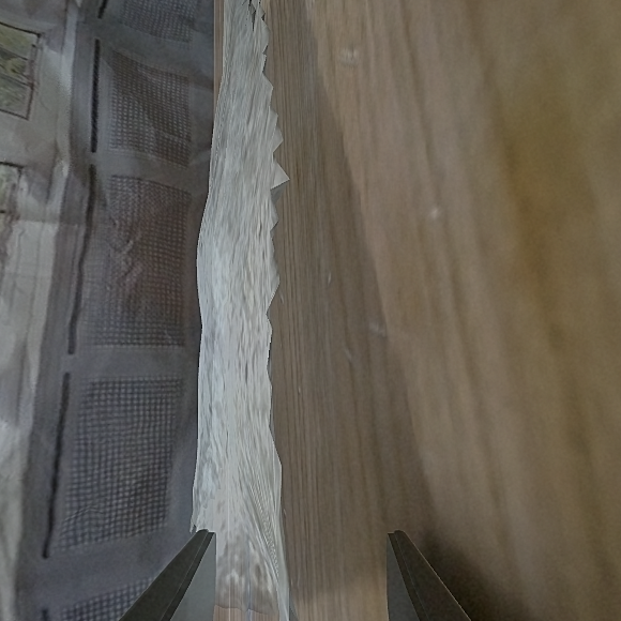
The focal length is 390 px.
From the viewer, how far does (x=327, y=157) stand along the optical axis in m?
0.110

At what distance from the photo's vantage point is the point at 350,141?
3.70 inches

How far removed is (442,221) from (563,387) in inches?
1.18

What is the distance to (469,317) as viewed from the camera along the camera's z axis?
54 millimetres

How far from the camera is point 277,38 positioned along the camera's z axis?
17.1cm

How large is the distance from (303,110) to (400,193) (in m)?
0.079

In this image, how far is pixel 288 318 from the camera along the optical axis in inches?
5.84

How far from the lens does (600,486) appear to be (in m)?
0.037

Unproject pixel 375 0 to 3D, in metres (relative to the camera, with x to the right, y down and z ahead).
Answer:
(0.014, -0.067, 0.082)

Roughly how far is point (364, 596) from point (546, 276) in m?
0.080

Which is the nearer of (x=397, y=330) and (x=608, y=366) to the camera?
(x=608, y=366)

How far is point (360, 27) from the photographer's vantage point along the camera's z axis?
8.9 centimetres

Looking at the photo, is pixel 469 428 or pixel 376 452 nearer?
pixel 469 428

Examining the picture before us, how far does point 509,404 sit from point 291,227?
11.1 cm

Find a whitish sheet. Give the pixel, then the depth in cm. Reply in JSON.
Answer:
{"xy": [229, 419], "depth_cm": 14.9}

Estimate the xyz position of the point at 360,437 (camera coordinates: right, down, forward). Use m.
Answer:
(0.011, 0.028, 0.088)

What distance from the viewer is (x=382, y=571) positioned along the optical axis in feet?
0.255

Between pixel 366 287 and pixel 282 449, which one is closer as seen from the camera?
pixel 366 287
